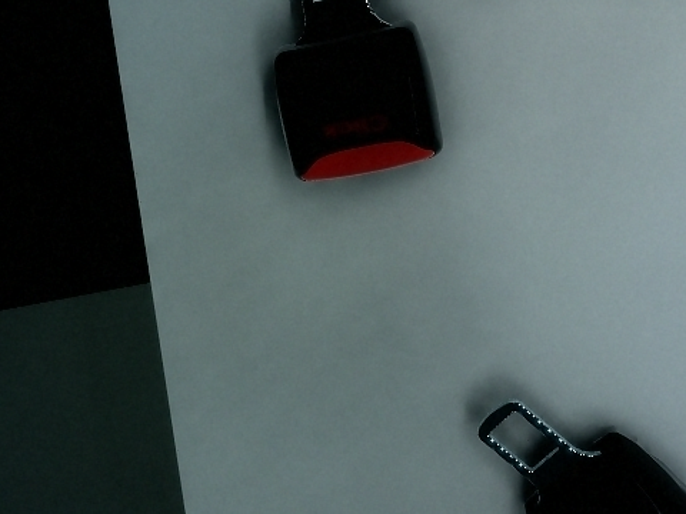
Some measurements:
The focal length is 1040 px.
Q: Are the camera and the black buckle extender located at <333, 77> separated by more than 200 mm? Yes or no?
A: yes
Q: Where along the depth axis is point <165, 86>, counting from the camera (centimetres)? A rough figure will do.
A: 36
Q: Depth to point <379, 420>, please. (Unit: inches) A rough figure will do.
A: 16
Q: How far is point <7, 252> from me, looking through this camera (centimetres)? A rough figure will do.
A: 76
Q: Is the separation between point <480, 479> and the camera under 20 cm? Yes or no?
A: no
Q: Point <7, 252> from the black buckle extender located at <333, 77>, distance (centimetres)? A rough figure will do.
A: 49
